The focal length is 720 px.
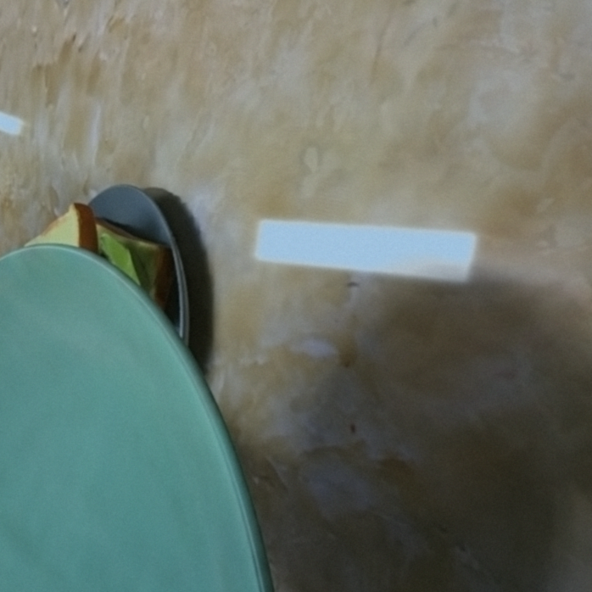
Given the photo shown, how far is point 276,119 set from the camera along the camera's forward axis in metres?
0.344

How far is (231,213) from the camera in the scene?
1.199 ft

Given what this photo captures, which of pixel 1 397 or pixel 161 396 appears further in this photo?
pixel 1 397

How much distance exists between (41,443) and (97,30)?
0.411 metres

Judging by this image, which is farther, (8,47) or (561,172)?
(8,47)

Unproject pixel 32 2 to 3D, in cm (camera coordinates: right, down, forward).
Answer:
(-23.6, -26.4, 63.0)

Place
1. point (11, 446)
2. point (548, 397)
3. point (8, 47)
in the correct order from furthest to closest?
point (8, 47) → point (548, 397) → point (11, 446)

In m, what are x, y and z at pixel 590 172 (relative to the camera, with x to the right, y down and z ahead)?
(0.090, -0.038, 0.223)

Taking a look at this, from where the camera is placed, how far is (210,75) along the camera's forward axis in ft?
1.288

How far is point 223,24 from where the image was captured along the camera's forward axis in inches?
15.25

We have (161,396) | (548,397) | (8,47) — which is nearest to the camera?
(161,396)

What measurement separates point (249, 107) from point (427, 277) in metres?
0.149

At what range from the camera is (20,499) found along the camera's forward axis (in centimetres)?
19.0

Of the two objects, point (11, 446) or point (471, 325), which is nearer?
point (11, 446)

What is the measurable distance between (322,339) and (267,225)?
2.69 inches

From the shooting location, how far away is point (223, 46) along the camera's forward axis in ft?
1.264

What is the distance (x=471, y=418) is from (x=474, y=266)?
0.052 metres

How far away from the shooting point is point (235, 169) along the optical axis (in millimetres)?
367

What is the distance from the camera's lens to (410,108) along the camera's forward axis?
0.280 metres

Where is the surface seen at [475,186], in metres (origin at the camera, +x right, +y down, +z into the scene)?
(0.063, -0.039, 0.255)

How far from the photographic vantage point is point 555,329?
0.747 ft

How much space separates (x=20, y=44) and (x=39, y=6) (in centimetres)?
4.7

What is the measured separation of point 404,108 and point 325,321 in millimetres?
92
